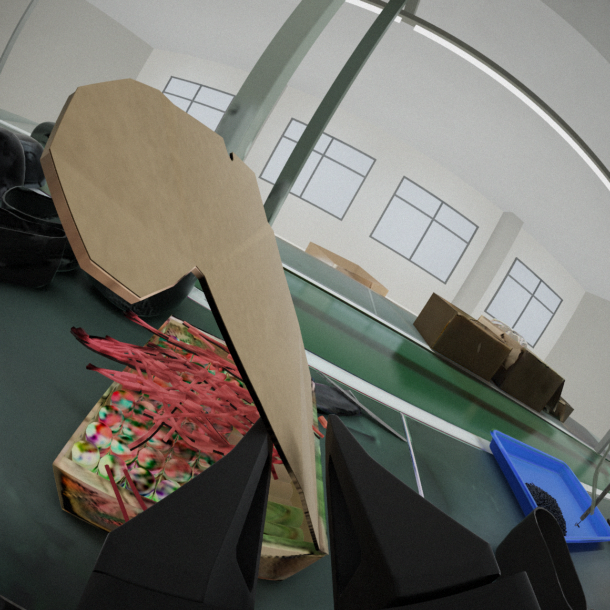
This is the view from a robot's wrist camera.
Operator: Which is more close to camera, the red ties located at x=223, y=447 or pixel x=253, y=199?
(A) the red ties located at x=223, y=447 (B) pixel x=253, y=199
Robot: A
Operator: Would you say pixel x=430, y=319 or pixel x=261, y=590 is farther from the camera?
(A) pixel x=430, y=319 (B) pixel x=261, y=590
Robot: A
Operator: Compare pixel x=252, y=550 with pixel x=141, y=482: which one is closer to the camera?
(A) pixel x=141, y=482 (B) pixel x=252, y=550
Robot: B
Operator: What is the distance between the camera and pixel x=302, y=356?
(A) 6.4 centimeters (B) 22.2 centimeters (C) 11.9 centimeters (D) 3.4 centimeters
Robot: B
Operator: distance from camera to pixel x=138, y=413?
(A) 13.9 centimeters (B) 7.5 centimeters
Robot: A
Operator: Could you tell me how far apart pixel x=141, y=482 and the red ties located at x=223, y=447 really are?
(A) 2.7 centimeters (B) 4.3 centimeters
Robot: B
